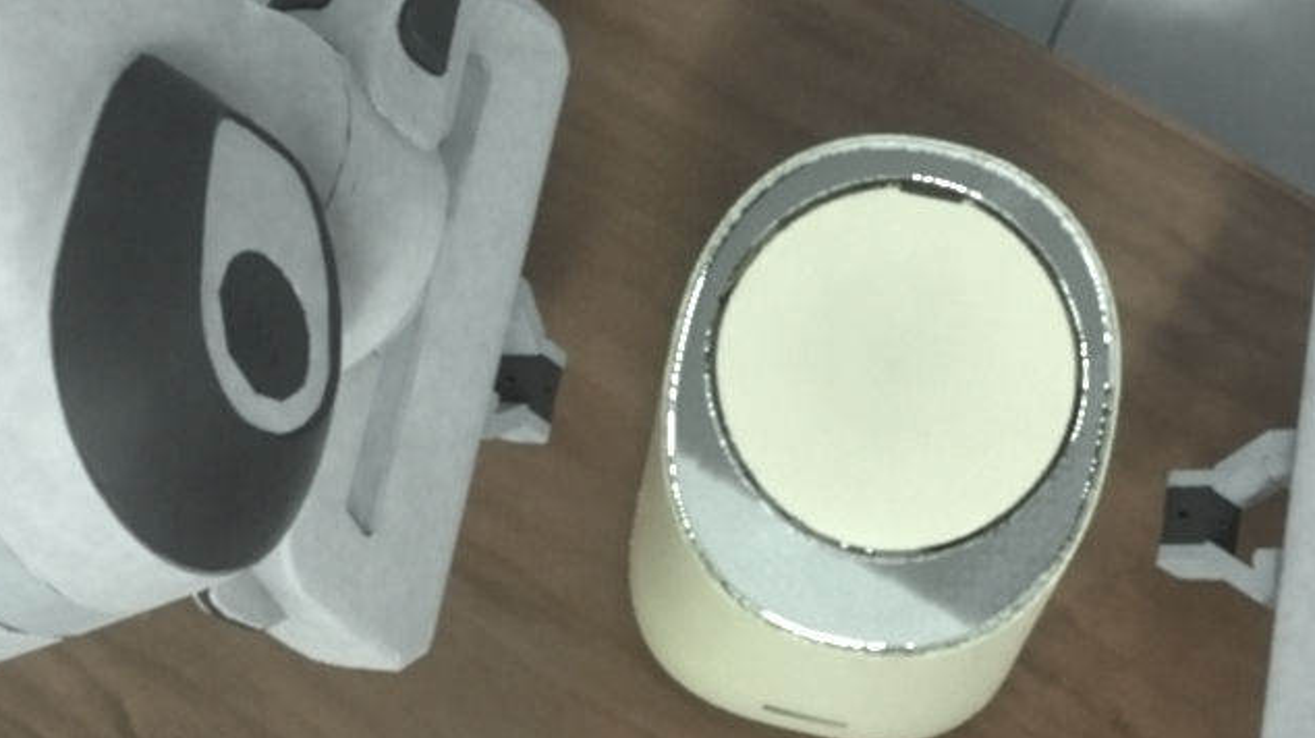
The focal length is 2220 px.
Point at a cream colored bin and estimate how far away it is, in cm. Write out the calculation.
Pixel: (843, 359)
Edge pixels: (662, 391), (1101, 485)
Apparent span = sqrt((1101 - 662)^2 + (485 - 391)^2) = 449 px
True span: about 12.5 cm
Depth = focal length * true span / apparent span = 2220 * 12.5 / 449 = 61.8 cm
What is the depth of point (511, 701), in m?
0.733
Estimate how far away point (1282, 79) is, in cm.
91.9
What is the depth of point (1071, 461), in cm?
62.0
